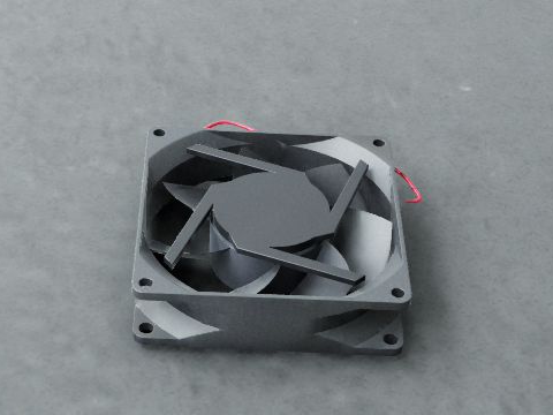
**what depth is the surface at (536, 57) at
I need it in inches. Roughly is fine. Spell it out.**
twenty-four inches

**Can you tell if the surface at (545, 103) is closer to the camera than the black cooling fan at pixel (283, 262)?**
no

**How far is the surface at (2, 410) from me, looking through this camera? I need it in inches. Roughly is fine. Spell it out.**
sixteen inches

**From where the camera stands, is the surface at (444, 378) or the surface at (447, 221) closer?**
the surface at (444, 378)

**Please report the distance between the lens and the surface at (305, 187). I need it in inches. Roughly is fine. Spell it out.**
eighteen inches

